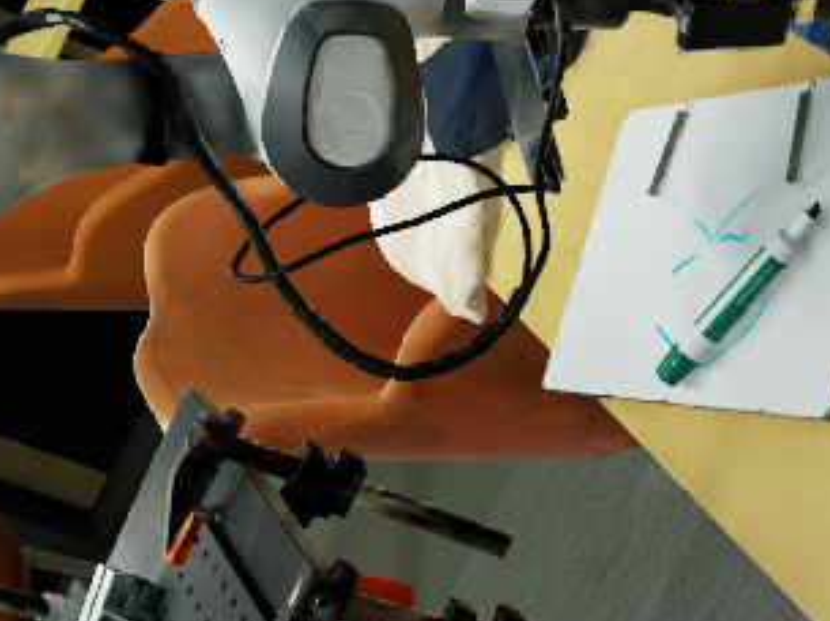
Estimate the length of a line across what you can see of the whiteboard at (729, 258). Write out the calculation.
Actual span ≈ 20.2 cm
Opposite edges: (691, 408), (774, 87)
Span in the image = √((774 - 691)² + (408 - 87)²) = 332 px
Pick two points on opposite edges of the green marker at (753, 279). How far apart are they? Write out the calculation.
Actual span ≈ 11.8 cm
Opposite edges: (685, 355), (819, 207)
Span in the image = √((819 - 685)² + (355 - 207)²) = 200 px
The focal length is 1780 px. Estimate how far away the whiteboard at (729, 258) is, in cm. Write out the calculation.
Depth = focal length × actual span / span in the image = 1780 × 20.2 / 332 = 108.3 cm
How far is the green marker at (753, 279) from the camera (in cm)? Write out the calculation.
Depth = focal length × actual span / span in the image = 1780 × 11.8 / 200 = 105.0 cm
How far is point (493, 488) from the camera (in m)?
2.749
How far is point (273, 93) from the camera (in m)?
0.933
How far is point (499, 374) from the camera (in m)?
1.583
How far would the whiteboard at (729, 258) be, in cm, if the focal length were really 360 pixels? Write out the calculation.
Depth = focal length × actual span / span in the image = 360 × 20.2 / 332 = 21.9 cm
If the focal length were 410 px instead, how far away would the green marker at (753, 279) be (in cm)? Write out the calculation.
Depth = focal length × actual span / span in the image = 410 × 11.8 / 200 = 24.2 cm
